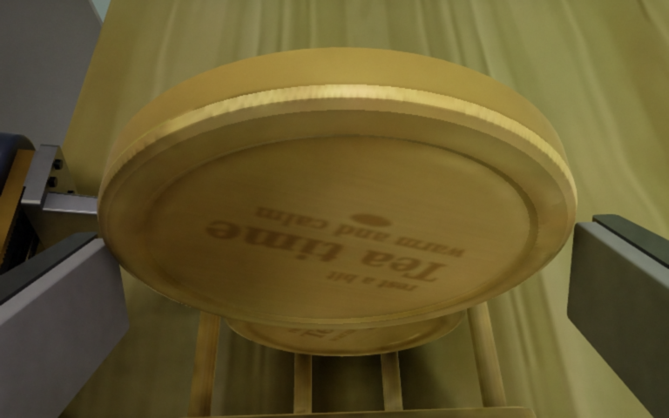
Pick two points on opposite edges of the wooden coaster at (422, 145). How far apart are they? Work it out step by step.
Physical size ~ 6.4 cm
Edges: (99, 188), (575, 188)
Apparent size = 575 - 99 = 476 px
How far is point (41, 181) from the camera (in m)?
0.18
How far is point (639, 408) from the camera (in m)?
0.20
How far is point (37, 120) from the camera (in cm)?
131.3
